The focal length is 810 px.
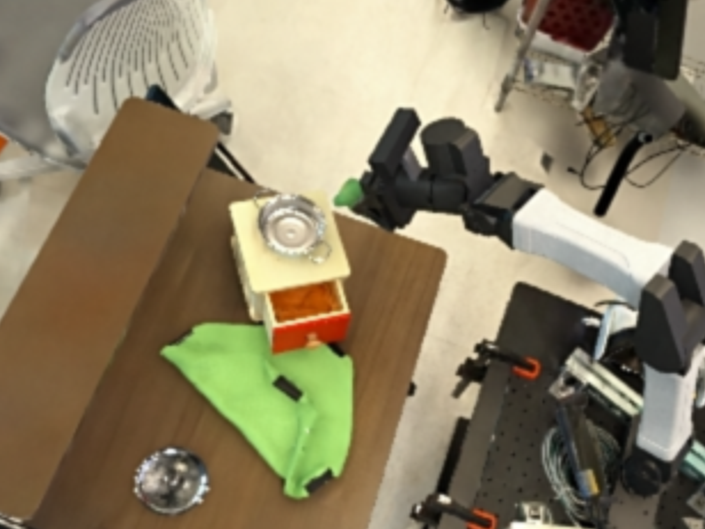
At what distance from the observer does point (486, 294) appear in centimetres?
218.2

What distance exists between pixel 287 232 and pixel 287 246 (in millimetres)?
23

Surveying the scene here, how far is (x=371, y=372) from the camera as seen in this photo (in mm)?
1275

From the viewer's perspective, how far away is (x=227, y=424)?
47.70 inches

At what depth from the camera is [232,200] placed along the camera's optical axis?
1.393m

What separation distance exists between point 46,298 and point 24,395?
13.6 cm

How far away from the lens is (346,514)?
3.824 feet

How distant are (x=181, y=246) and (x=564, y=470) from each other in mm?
697

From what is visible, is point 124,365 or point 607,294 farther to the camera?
point 607,294

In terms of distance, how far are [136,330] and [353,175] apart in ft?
3.746

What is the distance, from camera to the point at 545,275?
223.4 centimetres

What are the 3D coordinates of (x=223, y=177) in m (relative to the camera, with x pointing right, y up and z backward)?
(-0.204, 0.138, -1.412)

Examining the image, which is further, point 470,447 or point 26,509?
point 470,447

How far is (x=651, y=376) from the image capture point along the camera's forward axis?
0.946m

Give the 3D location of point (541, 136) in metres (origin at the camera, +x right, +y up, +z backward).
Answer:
(0.585, 0.382, -2.461)

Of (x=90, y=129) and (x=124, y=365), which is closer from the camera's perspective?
(x=124, y=365)

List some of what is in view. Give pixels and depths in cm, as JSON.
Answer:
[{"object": "green towel", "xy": [234, 372], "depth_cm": 124.8}, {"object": "wooden box", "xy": [268, 264], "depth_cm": 122.0}, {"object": "grey office chair", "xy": [65, 90], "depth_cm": 153.5}]

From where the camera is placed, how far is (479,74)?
253.8cm
